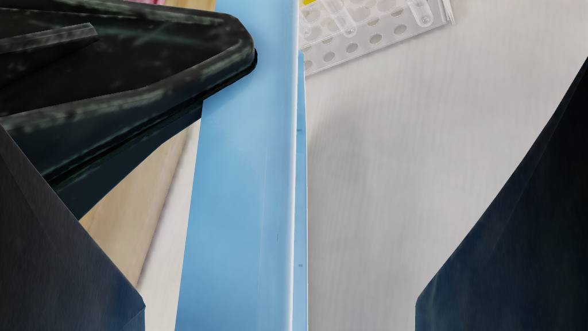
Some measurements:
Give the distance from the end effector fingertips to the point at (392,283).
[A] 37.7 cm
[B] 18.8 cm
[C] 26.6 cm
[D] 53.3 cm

[C]

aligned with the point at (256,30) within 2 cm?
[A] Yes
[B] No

[B]

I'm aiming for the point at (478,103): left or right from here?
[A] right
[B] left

[A]

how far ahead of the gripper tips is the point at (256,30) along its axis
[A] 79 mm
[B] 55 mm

[B]

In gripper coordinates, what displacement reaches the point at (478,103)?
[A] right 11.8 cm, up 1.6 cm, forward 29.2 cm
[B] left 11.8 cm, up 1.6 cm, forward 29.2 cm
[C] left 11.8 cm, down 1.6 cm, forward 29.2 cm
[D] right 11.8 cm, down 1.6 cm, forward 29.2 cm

[D]

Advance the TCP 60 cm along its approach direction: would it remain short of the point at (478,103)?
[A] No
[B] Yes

[A]

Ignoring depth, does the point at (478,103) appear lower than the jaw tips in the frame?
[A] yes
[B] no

[B]

